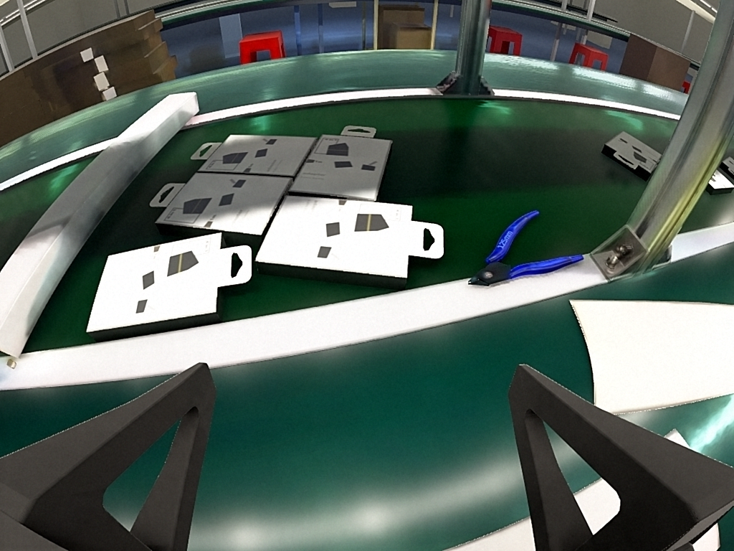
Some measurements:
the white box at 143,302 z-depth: 272 millimetres
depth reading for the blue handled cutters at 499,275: 304 millimetres
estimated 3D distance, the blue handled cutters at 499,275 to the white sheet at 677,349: 205 millimetres
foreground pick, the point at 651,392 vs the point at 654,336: The point at 651,392
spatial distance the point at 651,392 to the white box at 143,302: 448 millimetres
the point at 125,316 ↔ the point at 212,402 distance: 221 millimetres
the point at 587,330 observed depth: 271 millimetres
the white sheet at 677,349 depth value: 253 millimetres
